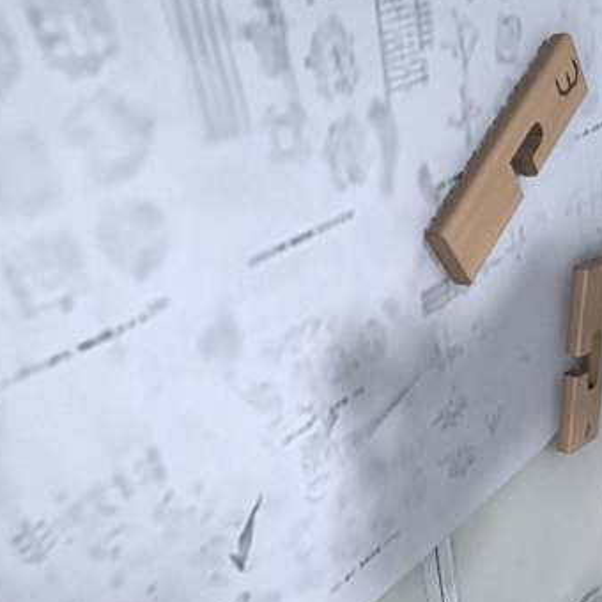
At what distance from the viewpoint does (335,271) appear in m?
0.213

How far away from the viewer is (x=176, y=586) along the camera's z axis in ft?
0.612

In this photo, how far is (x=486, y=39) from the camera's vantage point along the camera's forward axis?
0.245 meters

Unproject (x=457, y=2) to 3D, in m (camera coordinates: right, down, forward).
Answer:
(0.049, -0.091, 0.233)

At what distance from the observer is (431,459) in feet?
0.864

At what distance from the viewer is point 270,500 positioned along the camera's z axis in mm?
207

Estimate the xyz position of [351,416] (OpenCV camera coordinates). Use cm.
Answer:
(1.7, 4.2, 22.8)

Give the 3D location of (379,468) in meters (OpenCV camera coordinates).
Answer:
(0.029, 0.064, 0.243)

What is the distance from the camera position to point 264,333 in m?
0.197

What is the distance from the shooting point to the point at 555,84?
0.260 metres

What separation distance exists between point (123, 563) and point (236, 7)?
148mm

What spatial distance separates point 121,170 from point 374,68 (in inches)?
3.51

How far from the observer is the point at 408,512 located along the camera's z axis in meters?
0.259

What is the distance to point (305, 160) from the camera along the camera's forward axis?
19.9 cm
